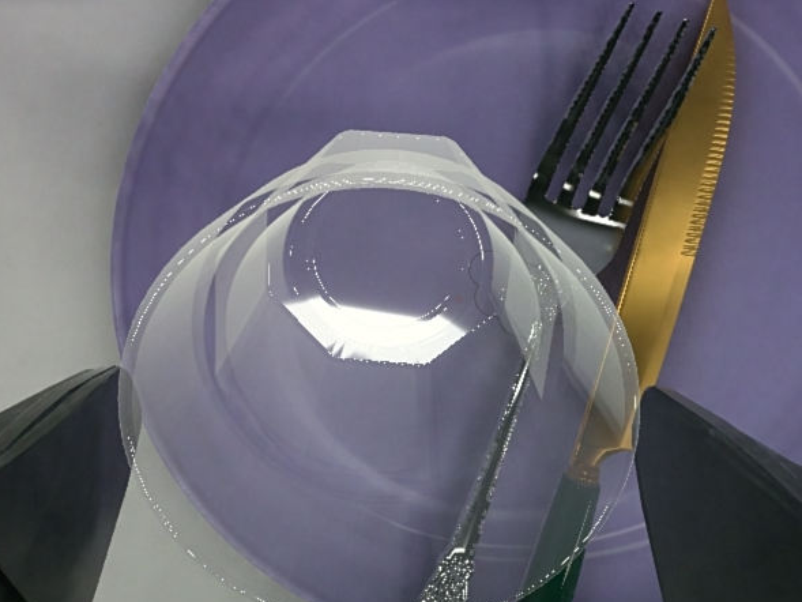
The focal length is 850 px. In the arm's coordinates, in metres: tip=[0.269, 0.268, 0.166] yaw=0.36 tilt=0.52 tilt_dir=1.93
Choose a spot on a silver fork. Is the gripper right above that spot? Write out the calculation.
Silver fork: at (583, 226)
Going straight down, the gripper lands at: (389, 253)
Error right in the picture ~ 0.047 m
Error up in the picture ~ 0.007 m
Picture right, in the arm's axes = (cos(yaw), sin(yaw)) = (cos(0.36), sin(0.36)) = (0.936, 0.352)
Picture up, in the arm's axes = (-sin(yaw), cos(yaw)) = (-0.352, 0.936)
Move = error right * picture right + error up * picture up = 0.047 * (0.936, 0.352) + 0.007 * (-0.352, 0.936) = (0.042, 0.023) m
Target = tip + move = (0.269, 0.268) + (0.042, 0.023) = (0.311, 0.291) m
Length of the move = sqrt(0.042**2 + 0.023**2) = 0.048 m
Lined up (within 0.02 m)? 0.048 >= 0.02, so no
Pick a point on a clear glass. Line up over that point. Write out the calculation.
Clear glass: at (371, 360)
Going straight down, the gripper lands at: (389, 253)
Error right in the picture ~ -0.004 m
Error up in the picture ~ -0.027 m
Picture right, in the arm's axes = (cos(yaw), sin(yaw)) = (cos(0.36), sin(0.36)) = (0.936, 0.352)
Picture up, in the arm's axes = (-sin(yaw), cos(yaw)) = (-0.352, 0.936)
Move = error right * picture right + error up * picture up = -0.004 * (0.936, 0.352) + (-0.027) * (-0.352, 0.936) = (0.006, -0.027) m
Target = tip + move = (0.269, 0.268) + (0.006, -0.027) = (0.275, 0.241) m
Length of the move = sqrt(0.006**2 + (-0.027)**2) = 0.028 m
Lined up to begin with (within 0.02 m)? 0.028 >= 0.02, so no
